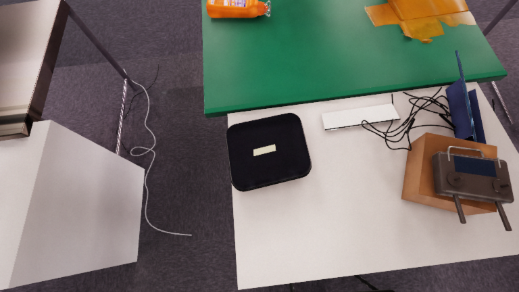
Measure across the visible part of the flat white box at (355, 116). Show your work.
True size ≈ 28.3 cm
Endpoints: (322, 122), (396, 111)
Size in the image = √((396 − 322)² + (122 − 111)²) = 75 px
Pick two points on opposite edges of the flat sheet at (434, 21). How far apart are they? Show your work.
True size ≈ 43.4 cm
Endpoints: (371, 21), (475, 21)
Size in the image = 475 − 371 = 104 px
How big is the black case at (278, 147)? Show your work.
True size ≈ 26.7 cm
Endpoints: (228, 160), (306, 141)
Size in the image = √((306 − 228)² + (160 − 141)²) = 80 px
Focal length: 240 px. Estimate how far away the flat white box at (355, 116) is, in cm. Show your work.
Depth = focal length × true size ÷ size in the image = 240 × 28.3 ÷ 75 = 90.6 cm
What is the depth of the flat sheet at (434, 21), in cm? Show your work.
Depth = focal length × true size ÷ size in the image = 240 × 43.4 ÷ 104 = 100.2 cm
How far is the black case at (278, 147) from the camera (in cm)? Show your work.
Depth = focal length × true size ÷ size in the image = 240 × 26.7 ÷ 80 = 80.1 cm
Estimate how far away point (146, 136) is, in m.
1.770
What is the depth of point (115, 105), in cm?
189.0
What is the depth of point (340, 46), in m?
1.026
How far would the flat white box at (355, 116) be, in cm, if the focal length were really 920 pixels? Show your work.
Depth = focal length × true size ÷ size in the image = 920 × 28.3 ÷ 75 = 347.1 cm
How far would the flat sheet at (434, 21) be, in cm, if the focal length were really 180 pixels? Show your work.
Depth = focal length × true size ÷ size in the image = 180 × 43.4 ÷ 104 = 75.1 cm
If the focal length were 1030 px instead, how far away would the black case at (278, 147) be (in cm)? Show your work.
Depth = focal length × true size ÷ size in the image = 1030 × 26.7 ÷ 80 = 343.8 cm
